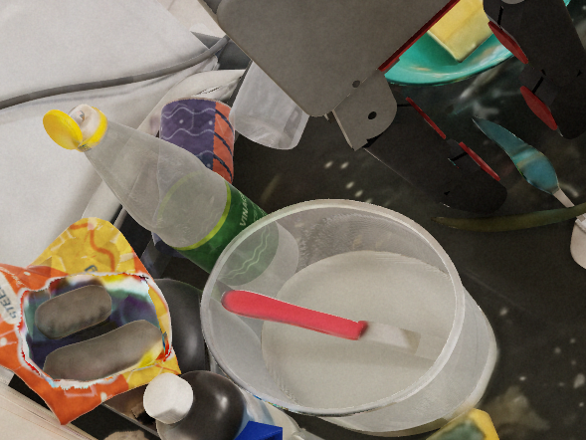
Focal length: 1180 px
Is pixel <329, 37> or is pixel <528, 100> the farther one from the camera?

Pixel <528, 100>, by depth.

From the camera's point of view, which is nearer: pixel <489, 56> or pixel <154, 346>?

It's pixel <154, 346>.

Tell me the distance from the viewpoint to the orange printed bag at <57, 335>.

Maybe 80 centimeters.

